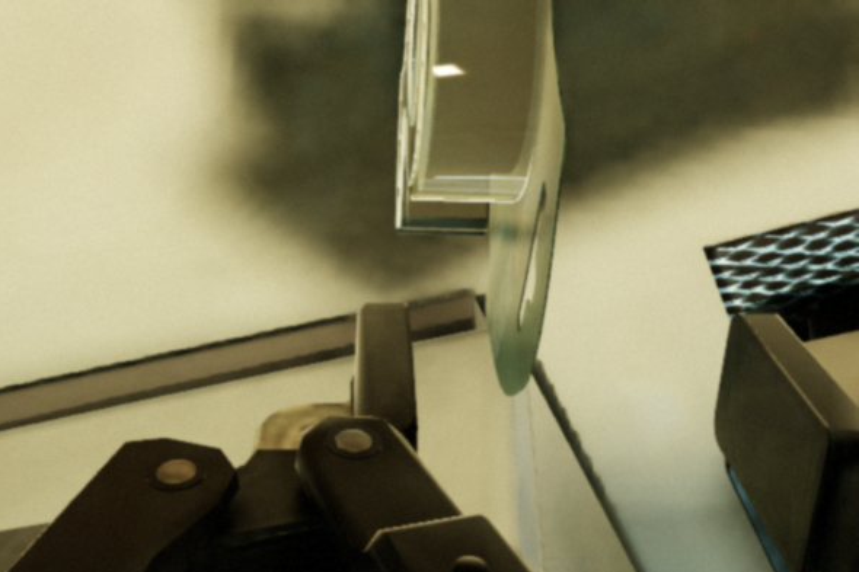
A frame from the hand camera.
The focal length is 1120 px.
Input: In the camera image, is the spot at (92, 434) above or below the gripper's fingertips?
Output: below
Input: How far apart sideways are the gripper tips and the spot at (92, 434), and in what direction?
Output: left by 0.12 m
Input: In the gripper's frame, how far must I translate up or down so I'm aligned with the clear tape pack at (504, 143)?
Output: up by 0.02 m
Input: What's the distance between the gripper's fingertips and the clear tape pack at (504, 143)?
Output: 0.06 m
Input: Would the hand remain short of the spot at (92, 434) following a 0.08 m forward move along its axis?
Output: yes
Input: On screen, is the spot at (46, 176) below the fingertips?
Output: no
